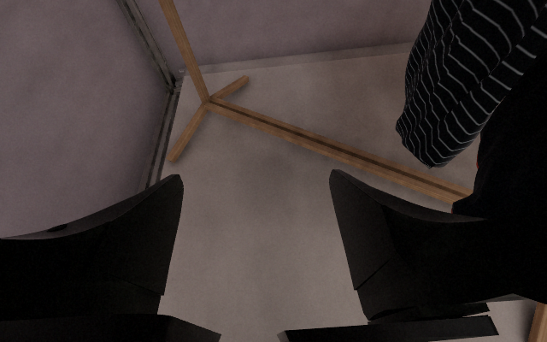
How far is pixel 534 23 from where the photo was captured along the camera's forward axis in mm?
92

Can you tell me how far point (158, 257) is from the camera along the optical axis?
11.8 centimetres

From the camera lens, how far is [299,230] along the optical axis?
407 millimetres

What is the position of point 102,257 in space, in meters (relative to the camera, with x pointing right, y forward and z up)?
(-0.054, 0.080, -0.027)

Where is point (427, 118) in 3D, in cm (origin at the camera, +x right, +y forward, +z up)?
(9.4, 15.3, 3.2)

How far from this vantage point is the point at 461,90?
13.3 cm

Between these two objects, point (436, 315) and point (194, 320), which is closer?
point (436, 315)

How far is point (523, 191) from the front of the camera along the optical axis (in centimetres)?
14.8

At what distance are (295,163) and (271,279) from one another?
0.208 meters

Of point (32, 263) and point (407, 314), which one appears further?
point (407, 314)

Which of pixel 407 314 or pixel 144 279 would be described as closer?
pixel 407 314

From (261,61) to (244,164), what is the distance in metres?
0.327

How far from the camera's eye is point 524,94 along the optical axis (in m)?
0.203

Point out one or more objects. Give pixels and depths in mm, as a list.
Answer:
- wooden clothes rack [412,181]: 378 mm

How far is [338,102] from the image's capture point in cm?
55.7

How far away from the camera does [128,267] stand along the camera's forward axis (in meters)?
0.094

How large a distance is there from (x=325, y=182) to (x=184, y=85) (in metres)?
0.439

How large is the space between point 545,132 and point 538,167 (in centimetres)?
2.2
